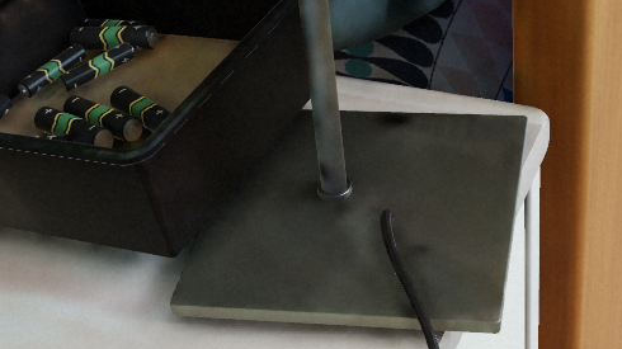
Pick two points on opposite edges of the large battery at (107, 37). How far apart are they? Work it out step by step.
Actual size: about 5.0 cm
Edges: (71, 39), (157, 36)
Apparent size = sqrt((157 - 71)^2 + (39 - 36)^2) = 86 px
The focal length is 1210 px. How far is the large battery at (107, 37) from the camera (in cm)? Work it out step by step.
Depth = focal length * actual size / apparent size = 1210 * 5.0 / 86 = 70.3 cm
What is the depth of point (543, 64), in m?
0.652
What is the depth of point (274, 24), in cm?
58.6
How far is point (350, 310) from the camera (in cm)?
53.8
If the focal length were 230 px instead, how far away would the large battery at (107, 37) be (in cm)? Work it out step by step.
Depth = focal length * actual size / apparent size = 230 * 5.0 / 86 = 13.4 cm
